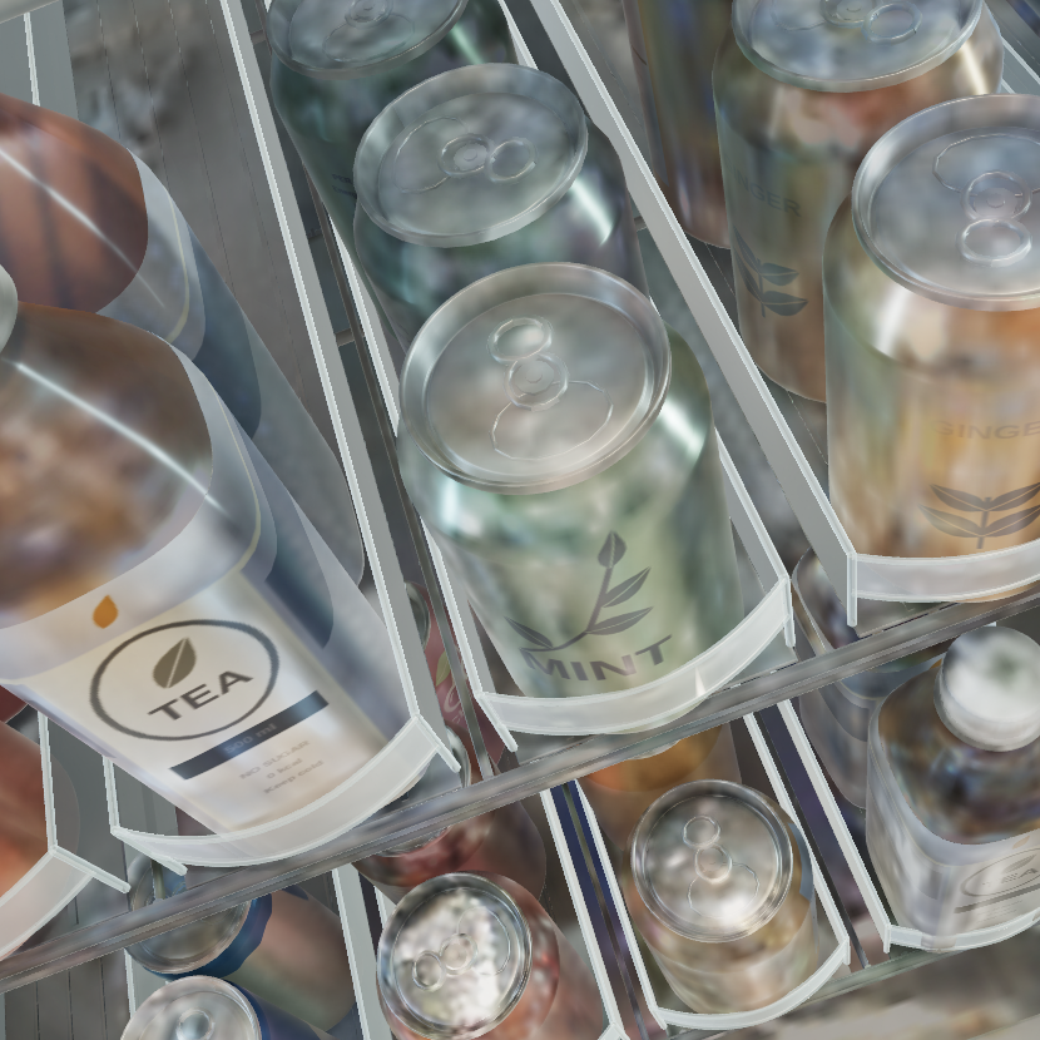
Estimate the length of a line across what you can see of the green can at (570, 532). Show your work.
Actual size ≈ 10.1 cm
Opposite edges: (527, 264), (597, 694)
Size in the image = sqrt((597 - 527)^2 + (694 - 264)^2) = 436 px
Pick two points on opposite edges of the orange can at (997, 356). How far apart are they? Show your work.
Actual size ≈ 10.2 cm
Opposite edges: (989, 94), (1003, 548)
Size in the image = sqrt((1003 - 989)^2 + (548 - 94)^2) = 454 px
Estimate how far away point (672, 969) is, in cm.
44.6
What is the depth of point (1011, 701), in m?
0.352
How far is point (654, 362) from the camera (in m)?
0.249
